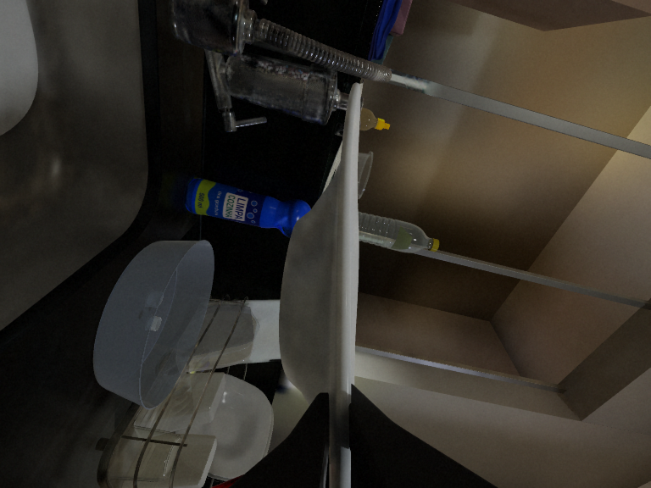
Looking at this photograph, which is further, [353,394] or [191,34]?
[191,34]

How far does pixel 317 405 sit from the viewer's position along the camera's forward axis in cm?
7.7

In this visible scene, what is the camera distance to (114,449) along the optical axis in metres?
0.433

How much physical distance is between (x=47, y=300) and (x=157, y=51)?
12.16 inches

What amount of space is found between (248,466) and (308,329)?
77.1cm

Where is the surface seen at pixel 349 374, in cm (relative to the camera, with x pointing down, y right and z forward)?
(3.0, 0.6, 7.0)

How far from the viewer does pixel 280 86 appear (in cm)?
39.5

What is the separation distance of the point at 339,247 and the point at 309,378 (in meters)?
0.072

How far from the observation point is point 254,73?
1.281 ft

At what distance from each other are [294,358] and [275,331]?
71.2 cm

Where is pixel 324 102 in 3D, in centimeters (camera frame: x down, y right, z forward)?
(-18.7, -0.2, 39.9)

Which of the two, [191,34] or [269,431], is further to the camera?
[269,431]

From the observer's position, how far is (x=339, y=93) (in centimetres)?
41.9

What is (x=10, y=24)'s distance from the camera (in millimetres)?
325

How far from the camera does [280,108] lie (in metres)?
0.417

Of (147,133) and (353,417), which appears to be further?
(147,133)

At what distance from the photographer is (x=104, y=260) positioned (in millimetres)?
371
